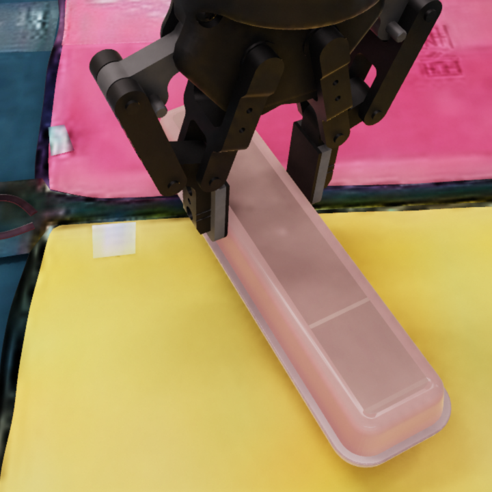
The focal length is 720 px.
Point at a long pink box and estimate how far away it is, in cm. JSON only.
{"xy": [352, 386], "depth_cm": 27.4}
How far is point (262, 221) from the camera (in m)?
0.321
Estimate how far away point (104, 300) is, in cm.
35.3
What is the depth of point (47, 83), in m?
0.446
